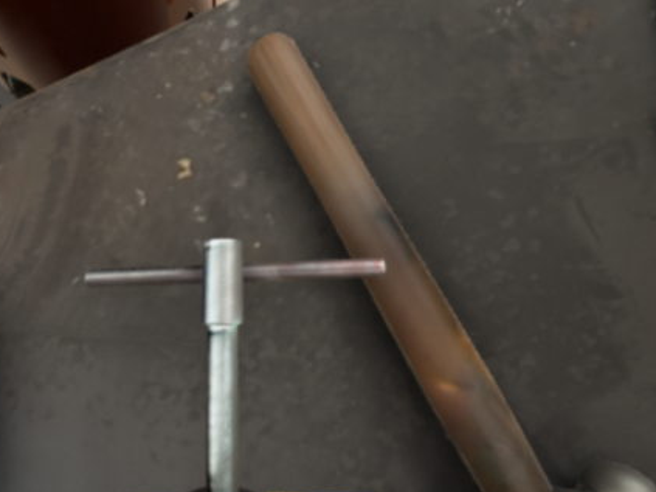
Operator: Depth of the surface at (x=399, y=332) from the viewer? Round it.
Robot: 0.16 metres
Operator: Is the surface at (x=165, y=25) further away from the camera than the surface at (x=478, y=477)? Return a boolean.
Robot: True
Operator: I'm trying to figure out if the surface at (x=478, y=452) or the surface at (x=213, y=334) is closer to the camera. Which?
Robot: The surface at (x=213, y=334)
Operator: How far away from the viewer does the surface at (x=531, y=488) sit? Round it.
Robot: 0.16 metres
